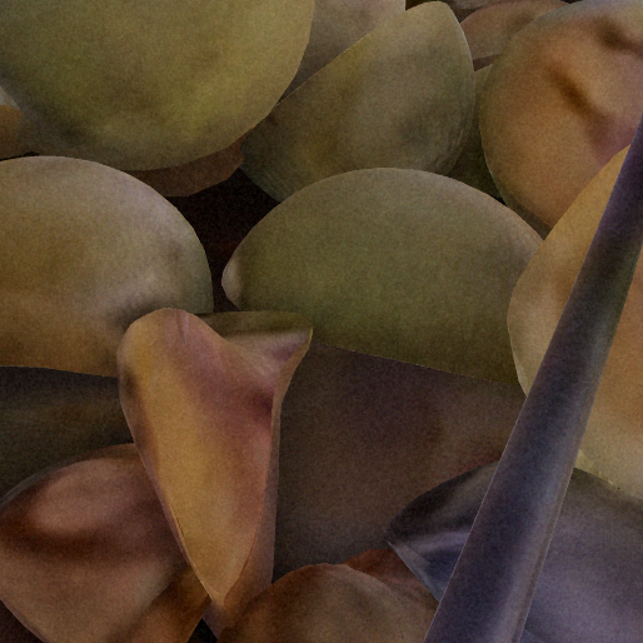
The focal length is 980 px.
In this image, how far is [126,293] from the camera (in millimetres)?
153

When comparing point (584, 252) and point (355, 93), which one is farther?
point (355, 93)

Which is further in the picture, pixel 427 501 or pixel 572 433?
pixel 427 501

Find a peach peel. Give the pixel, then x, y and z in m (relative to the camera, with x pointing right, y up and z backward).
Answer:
[228, 367], at (-0.011, -0.005, -0.119)

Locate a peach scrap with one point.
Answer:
[66,558]

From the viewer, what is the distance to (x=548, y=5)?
0.268 m

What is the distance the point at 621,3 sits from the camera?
199 millimetres

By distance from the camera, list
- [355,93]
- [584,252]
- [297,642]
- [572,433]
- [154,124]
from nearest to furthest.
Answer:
[572,433], [297,642], [584,252], [154,124], [355,93]

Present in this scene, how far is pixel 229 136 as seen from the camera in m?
0.179

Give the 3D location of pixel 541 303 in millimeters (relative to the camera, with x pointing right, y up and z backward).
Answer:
(31, 3, -138)

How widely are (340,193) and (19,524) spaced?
0.078 m

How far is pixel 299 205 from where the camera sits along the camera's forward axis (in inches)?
6.67

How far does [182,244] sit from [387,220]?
1.42 inches

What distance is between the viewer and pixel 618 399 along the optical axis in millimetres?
120

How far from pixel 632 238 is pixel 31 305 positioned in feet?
0.292

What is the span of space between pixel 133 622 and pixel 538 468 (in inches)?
2.63

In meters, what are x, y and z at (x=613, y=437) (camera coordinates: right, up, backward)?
(0.035, -0.014, -0.116)

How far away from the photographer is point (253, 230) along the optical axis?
0.580 ft

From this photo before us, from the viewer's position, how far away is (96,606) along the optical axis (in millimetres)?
112
